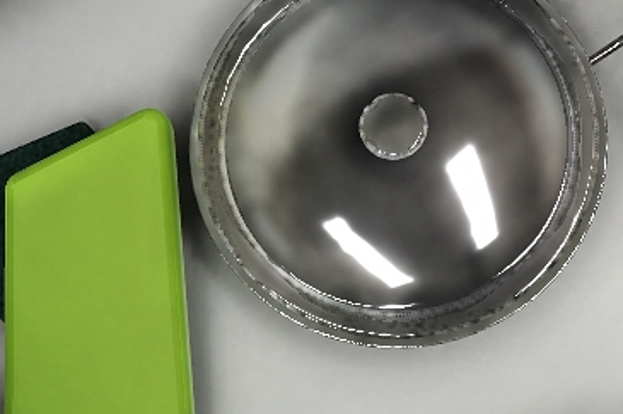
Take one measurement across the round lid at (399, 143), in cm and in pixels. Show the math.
Actual size: about 9.6 cm
Edge pixels: (197, 143), (599, 143)
Size in pixels = 599 - 197 = 402 px
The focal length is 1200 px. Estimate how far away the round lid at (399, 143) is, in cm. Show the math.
Depth = focal length * actual size / size in pixels = 1200 * 9.6 / 402 = 28.7 cm
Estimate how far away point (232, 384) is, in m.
0.314
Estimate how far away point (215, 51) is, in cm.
30.0
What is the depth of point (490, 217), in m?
0.281
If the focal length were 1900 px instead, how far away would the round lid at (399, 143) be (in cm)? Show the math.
Depth = focal length * actual size / size in pixels = 1900 * 9.6 / 402 = 45.4 cm
